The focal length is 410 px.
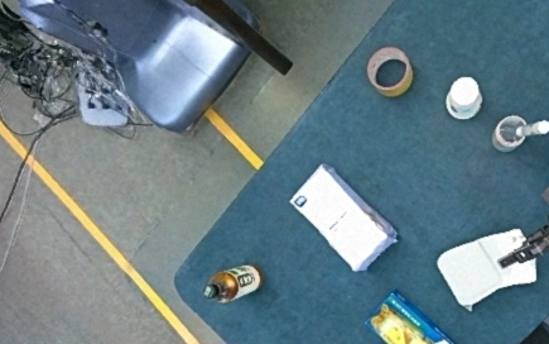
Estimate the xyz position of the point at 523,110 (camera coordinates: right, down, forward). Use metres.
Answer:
(0.533, -0.130, 0.800)

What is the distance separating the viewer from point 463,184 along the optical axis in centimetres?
83.9

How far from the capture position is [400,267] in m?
0.883

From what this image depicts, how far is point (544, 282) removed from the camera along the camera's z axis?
0.747 m

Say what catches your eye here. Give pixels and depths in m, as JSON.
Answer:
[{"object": "white tissue pack", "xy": [366, 232], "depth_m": 0.815}, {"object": "drink bottle", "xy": [227, 280], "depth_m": 0.893}]

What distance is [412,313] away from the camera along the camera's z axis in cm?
81.7

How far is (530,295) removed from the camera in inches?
29.78

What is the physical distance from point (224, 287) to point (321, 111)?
0.453 m

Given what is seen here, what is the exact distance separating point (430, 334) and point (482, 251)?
21.4 centimetres

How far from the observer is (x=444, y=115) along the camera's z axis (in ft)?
2.854

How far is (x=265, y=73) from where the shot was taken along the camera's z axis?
1907mm

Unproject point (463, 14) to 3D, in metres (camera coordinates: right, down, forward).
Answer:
(0.421, -0.337, 0.872)

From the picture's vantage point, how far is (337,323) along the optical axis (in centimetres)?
93.6
